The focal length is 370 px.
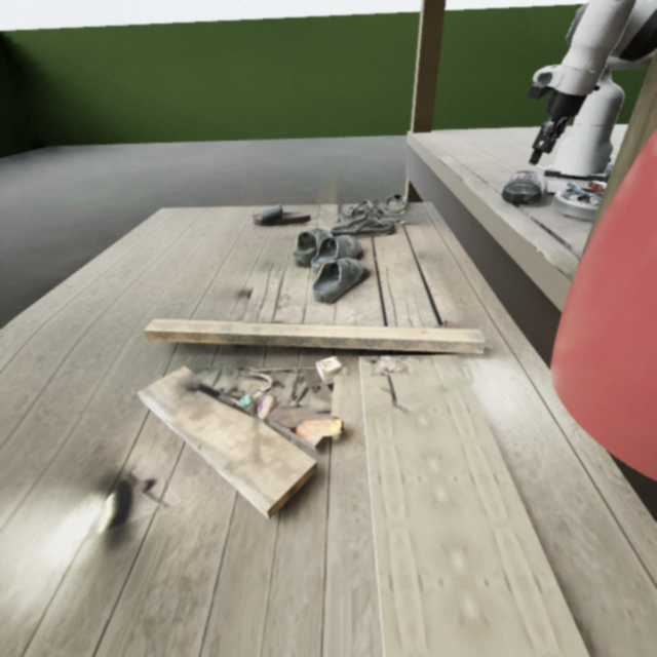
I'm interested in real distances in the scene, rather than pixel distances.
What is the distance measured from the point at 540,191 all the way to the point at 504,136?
131.0cm

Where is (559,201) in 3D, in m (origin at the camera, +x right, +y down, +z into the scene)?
(0.570, -0.312, 0.906)

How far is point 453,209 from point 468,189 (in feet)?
0.714

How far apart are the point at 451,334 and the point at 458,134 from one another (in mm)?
1793

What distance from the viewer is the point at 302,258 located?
1.157m

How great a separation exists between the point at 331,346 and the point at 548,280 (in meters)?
0.446

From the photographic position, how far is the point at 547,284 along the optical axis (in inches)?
27.98

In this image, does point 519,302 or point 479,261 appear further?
point 479,261

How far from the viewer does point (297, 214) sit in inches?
61.25

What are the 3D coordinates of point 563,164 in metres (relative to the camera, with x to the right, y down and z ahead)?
(0.765, -0.534, 1.198)

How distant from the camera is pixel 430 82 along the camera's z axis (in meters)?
2.067

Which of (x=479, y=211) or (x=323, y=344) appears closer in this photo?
(x=323, y=344)

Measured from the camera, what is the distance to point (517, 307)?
87.2 centimetres

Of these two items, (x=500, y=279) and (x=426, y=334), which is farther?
(x=500, y=279)

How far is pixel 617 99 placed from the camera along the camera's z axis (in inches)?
41.73

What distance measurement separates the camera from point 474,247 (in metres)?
1.156

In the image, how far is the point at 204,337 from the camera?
0.811 meters
